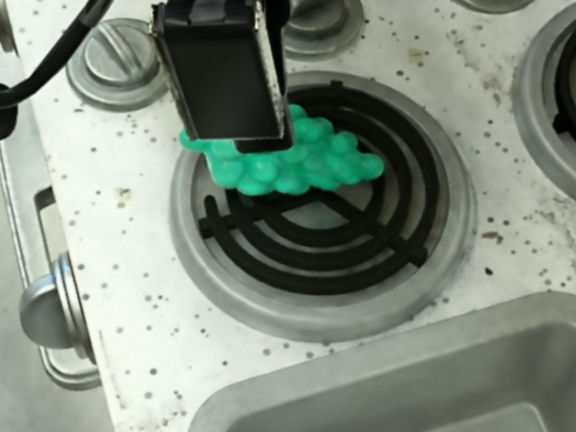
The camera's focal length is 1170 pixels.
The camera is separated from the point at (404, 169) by 20.2 inches.
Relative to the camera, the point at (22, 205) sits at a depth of 26.5 inches.
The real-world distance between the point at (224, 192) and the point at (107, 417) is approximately 23.5 inches.
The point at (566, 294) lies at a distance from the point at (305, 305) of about 4.4 inches.
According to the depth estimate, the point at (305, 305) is 19.4 inches from the camera.
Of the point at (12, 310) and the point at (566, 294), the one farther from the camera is the point at (12, 310).
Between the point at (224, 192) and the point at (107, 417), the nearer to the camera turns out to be the point at (224, 192).
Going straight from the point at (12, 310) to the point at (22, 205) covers 18.5 inches.
